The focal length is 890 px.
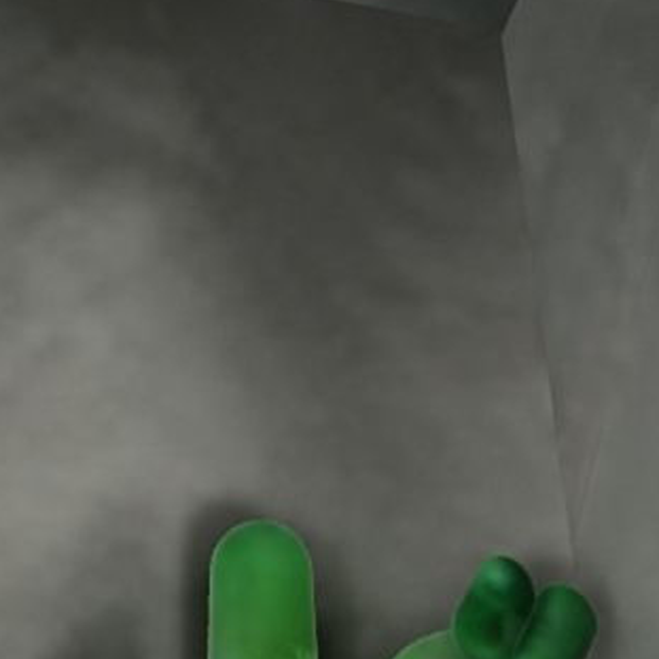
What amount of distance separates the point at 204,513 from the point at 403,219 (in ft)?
0.34

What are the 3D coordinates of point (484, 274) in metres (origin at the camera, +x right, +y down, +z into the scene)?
(0.043, -0.016, 0.253)

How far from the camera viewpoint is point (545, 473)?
0.22m

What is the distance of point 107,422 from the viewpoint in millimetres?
203

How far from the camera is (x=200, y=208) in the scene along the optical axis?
0.24 meters

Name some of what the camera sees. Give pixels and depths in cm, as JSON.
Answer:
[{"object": "toy cucumber", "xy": [261, 624], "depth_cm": 16.9}]

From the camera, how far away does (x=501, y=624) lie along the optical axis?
16.3cm

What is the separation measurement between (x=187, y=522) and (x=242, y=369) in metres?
0.04

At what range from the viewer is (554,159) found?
0.26m

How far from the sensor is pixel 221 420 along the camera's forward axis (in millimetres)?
210

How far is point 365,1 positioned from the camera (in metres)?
0.31

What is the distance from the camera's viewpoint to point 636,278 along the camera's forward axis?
7.89 inches

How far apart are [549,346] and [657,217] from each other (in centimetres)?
5.7

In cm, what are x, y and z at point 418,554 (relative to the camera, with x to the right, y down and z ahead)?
(1.9, 4.8, 20.5)
